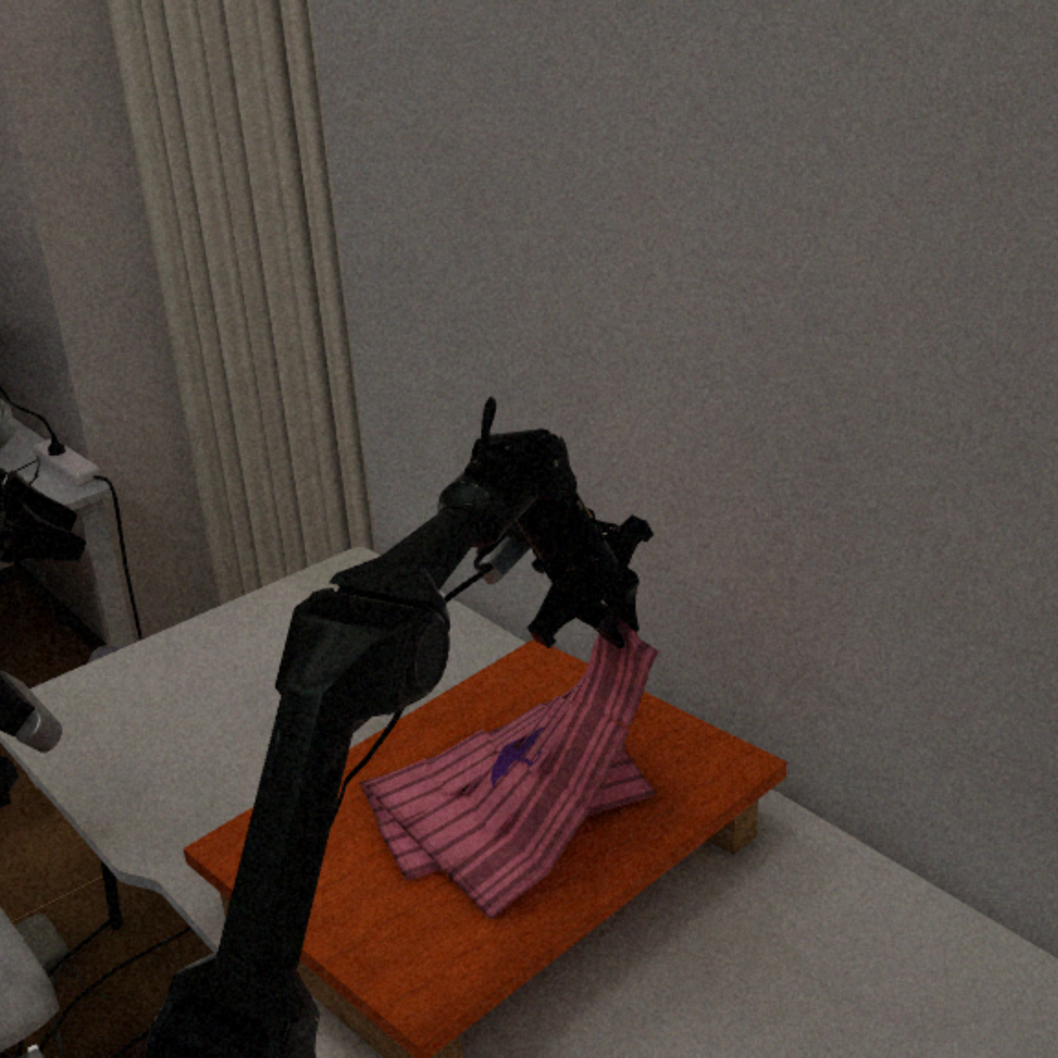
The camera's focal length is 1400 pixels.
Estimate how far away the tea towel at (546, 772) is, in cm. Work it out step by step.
True size ≈ 27.1 cm
Endpoints: (398, 868), (633, 717)
Apparent size = √((633 − 398)² + (868 − 717)²) = 279 px
Depth = focal length × true size / apparent size = 1400 × 27.1 / 279 = 136.0 cm
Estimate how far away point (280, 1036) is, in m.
0.858
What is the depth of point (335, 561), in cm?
210.5
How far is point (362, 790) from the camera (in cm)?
146.7
